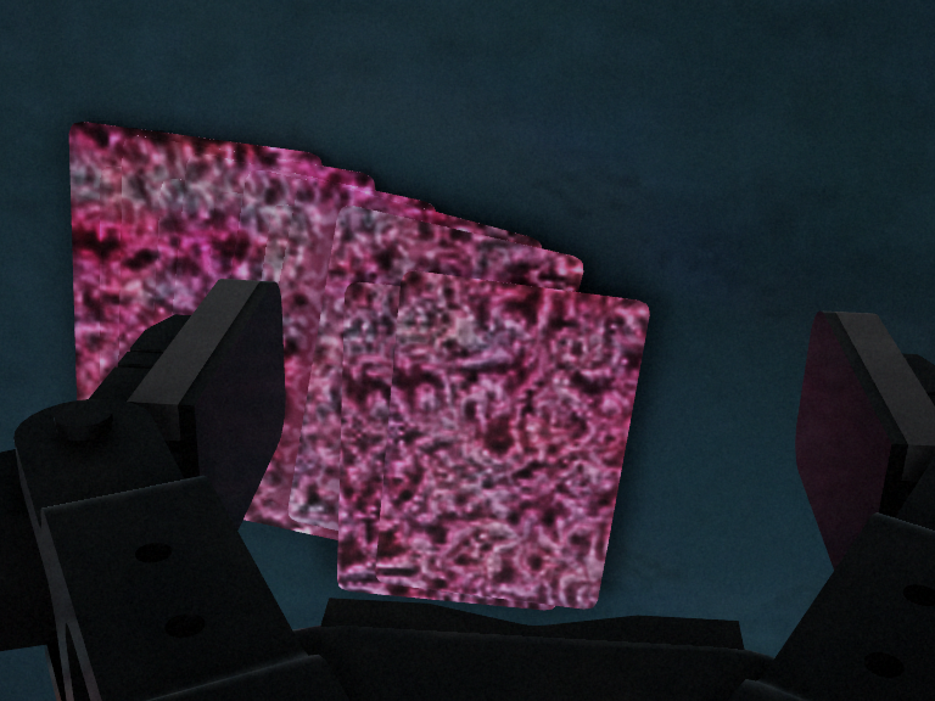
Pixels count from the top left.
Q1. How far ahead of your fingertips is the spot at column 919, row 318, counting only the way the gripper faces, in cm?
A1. 12.4 cm

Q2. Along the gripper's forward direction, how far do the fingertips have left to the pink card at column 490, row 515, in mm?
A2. 116 mm

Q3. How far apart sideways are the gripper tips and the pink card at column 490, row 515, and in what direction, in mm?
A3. left 15 mm

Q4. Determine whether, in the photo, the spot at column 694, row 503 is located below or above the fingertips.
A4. below

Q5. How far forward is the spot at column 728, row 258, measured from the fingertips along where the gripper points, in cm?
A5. 12.5 cm

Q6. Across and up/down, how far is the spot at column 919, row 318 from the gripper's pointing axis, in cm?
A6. right 8.6 cm and down 4.4 cm

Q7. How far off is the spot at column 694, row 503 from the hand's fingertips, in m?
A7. 0.162 m

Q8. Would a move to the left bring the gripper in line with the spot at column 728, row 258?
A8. nope

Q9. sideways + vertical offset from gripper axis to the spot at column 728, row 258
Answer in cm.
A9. right 4.1 cm and down 3.0 cm

